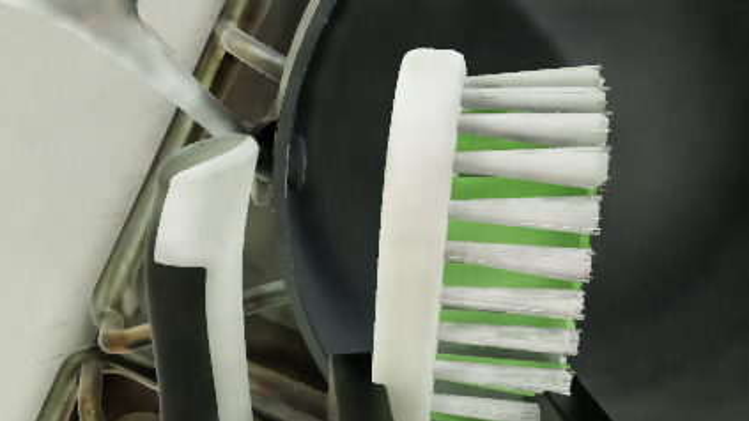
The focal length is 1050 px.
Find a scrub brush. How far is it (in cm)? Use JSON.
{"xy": [477, 250], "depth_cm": 14.4}
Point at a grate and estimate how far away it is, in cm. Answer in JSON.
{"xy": [138, 338], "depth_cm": 32.1}
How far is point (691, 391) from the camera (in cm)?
30.3
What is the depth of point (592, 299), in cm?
31.5
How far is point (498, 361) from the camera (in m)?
0.157
